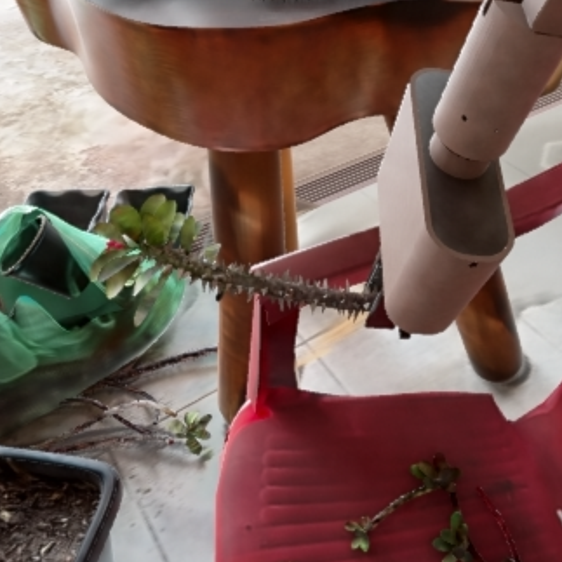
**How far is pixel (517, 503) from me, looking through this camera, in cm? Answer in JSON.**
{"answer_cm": 69.3}

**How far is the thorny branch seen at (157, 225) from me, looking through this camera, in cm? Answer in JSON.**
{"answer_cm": 52.7}

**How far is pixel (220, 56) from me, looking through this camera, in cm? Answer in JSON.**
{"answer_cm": 66.4}

